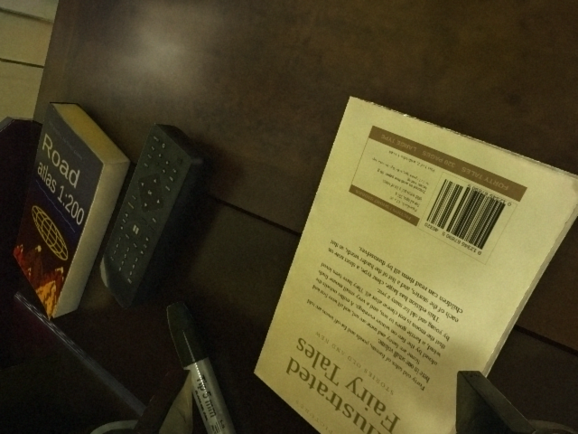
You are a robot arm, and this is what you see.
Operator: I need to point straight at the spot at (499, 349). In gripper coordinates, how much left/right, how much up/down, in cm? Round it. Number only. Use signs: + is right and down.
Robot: [10, 2]
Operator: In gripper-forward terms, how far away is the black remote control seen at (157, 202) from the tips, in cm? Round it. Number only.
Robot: 20
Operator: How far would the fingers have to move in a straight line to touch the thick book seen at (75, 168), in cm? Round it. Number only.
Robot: 35
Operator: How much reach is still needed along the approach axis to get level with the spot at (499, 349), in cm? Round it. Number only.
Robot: 8
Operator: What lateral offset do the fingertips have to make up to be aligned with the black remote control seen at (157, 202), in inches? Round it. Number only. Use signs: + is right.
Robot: -5
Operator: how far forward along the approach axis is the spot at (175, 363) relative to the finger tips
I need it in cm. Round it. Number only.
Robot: 24
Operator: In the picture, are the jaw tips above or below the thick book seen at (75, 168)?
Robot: below
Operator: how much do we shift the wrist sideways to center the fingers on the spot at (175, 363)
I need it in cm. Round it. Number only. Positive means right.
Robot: -11
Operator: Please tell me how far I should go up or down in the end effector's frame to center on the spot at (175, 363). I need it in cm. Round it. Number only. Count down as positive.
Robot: 10
